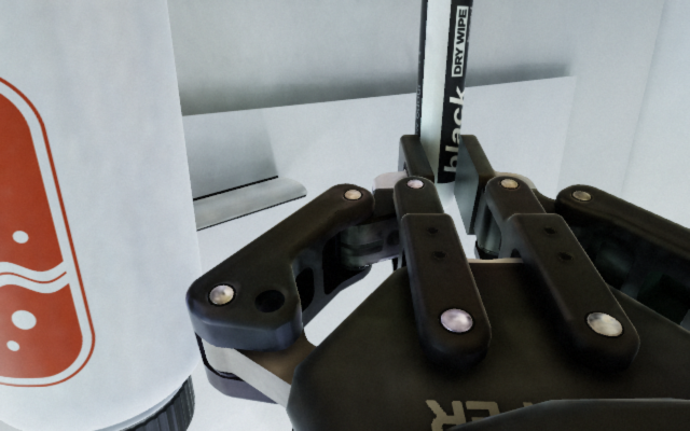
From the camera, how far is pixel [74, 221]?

0.137 m

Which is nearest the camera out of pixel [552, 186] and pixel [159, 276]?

Pixel [159, 276]

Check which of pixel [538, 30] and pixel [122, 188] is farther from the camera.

Pixel [538, 30]

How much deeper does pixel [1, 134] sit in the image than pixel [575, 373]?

0.048 m

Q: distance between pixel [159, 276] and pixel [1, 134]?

0.067 m

